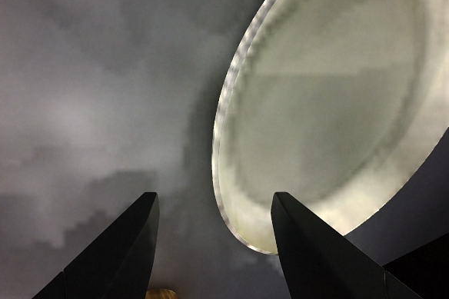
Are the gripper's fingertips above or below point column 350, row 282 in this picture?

above

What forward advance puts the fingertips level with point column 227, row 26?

5.6 cm

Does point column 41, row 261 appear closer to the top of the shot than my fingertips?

no

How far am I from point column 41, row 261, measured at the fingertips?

9.9 cm

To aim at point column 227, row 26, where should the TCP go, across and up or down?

0.7 cm right, 5.2 cm up

